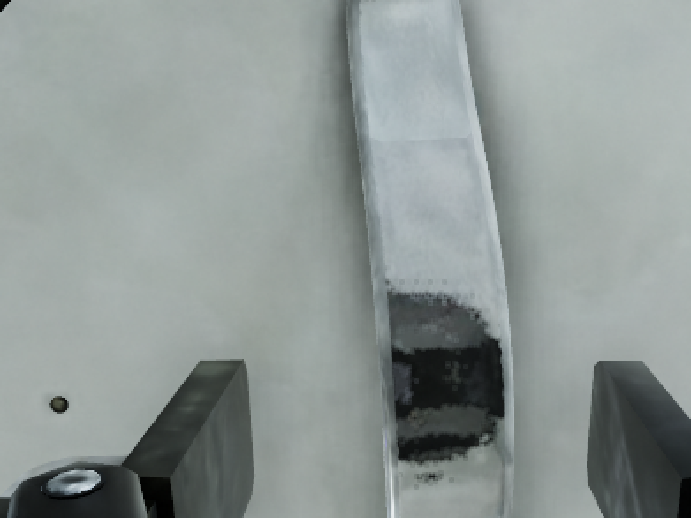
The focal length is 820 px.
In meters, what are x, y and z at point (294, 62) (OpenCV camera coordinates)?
(-0.009, -0.037, 0.159)

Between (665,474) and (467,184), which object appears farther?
(467,184)

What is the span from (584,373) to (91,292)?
0.329 ft

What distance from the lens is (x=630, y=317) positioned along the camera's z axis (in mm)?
166

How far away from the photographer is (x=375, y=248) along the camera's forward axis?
0.140 meters

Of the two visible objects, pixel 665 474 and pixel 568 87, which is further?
pixel 568 87

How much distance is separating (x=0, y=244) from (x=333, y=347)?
0.214 ft

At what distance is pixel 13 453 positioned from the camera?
0.164m

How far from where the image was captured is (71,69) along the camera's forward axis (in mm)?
158

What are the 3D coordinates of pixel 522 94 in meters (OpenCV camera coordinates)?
(0.035, -0.032, 0.161)

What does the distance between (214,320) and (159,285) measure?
0.040 ft

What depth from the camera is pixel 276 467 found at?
6.54 inches

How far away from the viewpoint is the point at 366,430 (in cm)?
16.6

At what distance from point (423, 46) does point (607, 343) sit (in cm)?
7.1

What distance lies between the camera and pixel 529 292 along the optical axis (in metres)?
0.165

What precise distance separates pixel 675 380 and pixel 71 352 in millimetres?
124

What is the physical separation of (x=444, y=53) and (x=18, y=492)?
108mm

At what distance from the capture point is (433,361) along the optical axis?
0.136 meters

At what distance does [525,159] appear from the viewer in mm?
162

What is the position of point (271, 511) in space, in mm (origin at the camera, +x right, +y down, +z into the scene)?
(-15, 52, 167)
